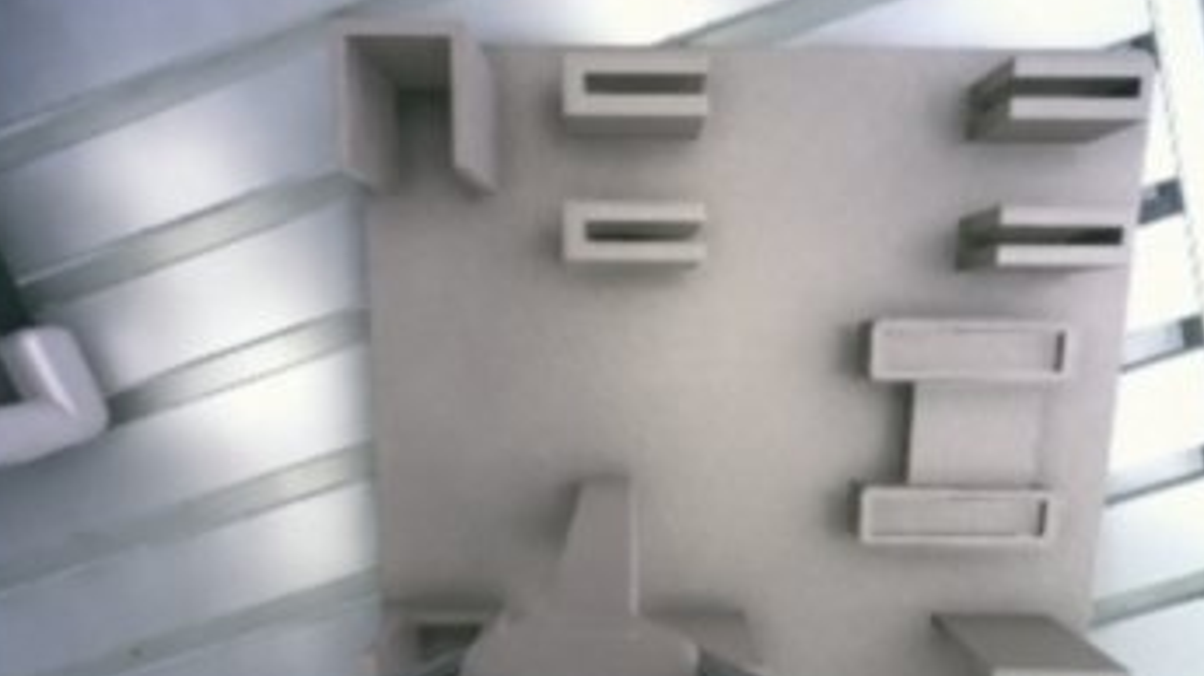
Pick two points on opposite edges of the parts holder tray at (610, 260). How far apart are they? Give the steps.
Real size ≈ 21.7 cm
Edge pixels: (374, 462), (1105, 479)
Size in the image = √((1105 - 374)² + (479 - 462)²) = 731 px
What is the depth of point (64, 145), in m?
0.22
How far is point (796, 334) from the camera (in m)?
0.21
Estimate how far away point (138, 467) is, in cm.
23.3
